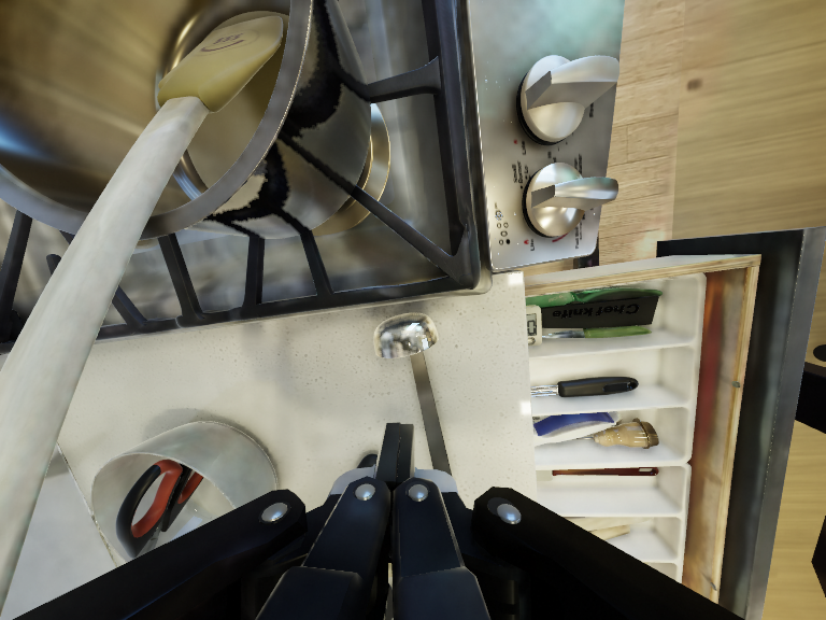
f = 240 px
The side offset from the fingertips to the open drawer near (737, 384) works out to 39 centimetres right.
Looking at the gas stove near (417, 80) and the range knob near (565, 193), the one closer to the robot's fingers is the range knob.
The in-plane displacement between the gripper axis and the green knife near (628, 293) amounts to 31 centimetres right and 9 centimetres up.
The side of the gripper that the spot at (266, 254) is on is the left.
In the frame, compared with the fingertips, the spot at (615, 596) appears lower.
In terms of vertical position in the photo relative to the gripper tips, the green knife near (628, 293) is further up.
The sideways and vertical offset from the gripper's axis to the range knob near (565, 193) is 10 centimetres right and 14 centimetres up.
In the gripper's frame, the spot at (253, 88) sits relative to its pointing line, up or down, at 21 centimetres up.
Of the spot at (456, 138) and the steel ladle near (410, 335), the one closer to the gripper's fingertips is the steel ladle near (410, 335).
